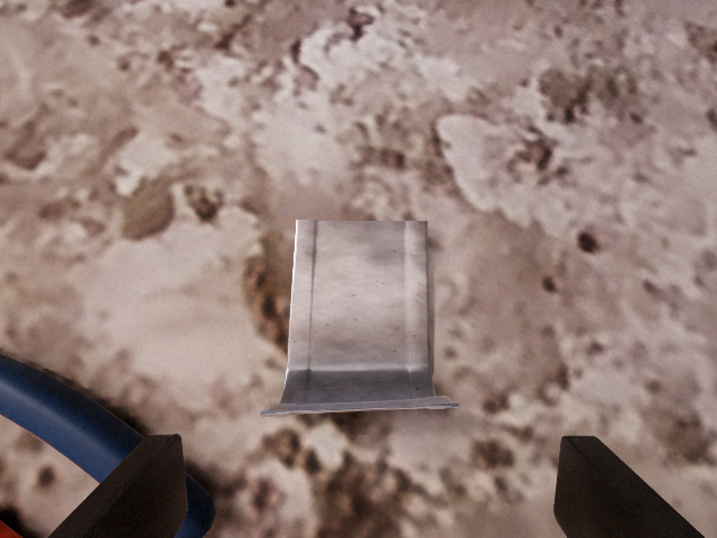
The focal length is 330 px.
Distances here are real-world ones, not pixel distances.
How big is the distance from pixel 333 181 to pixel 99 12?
0.15 metres

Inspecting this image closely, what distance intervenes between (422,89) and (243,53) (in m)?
0.09

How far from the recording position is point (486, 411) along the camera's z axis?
0.399ft

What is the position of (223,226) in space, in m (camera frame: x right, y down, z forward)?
(-0.056, -0.018, 0.137)

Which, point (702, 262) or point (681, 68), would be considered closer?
point (702, 262)

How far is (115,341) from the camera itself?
12.7cm

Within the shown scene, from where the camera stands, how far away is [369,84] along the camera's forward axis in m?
0.15

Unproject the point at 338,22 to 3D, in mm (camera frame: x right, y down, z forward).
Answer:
(-10, -121, 162)

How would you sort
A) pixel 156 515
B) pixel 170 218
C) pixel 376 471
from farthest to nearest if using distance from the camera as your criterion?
pixel 170 218 → pixel 376 471 → pixel 156 515

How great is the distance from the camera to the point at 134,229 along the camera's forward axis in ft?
0.45

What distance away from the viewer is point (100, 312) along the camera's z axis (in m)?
0.13

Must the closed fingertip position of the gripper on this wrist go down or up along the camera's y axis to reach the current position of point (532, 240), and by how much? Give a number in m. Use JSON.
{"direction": "up", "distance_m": 0.057}

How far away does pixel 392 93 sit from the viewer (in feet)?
0.50

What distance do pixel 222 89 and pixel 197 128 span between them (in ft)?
0.07

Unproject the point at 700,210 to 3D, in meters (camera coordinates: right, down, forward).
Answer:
(0.146, -0.025, 0.140)

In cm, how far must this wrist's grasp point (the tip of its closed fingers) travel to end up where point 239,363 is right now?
6.1

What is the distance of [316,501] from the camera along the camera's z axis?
0.12 meters

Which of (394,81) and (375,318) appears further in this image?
(394,81)

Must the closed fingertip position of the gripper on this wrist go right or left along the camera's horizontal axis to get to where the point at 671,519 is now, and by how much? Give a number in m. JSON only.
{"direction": "right", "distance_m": 0.047}

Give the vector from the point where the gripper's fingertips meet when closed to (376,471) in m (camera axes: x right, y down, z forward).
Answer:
(0.004, 0.027, 0.028)

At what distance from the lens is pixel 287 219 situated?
138 millimetres

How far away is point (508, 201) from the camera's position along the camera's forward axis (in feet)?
0.46

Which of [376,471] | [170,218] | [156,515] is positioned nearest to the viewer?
[156,515]

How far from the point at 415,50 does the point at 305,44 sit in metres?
0.05

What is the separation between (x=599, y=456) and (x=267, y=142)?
0.15 metres

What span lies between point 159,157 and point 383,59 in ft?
0.37

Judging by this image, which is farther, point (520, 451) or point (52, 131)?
point (52, 131)
